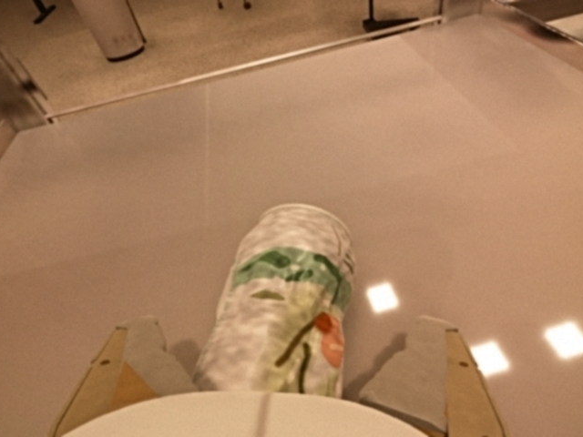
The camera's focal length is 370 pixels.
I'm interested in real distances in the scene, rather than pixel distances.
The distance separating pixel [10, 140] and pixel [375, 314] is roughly 46.0 centimetres.
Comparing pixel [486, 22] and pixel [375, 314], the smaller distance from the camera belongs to pixel [375, 314].
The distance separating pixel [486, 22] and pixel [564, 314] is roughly 37.9 centimetres.
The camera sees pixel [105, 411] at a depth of 8.5 centimetres.
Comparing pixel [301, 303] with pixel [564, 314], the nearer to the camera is pixel [301, 303].
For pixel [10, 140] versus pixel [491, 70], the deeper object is pixel [10, 140].
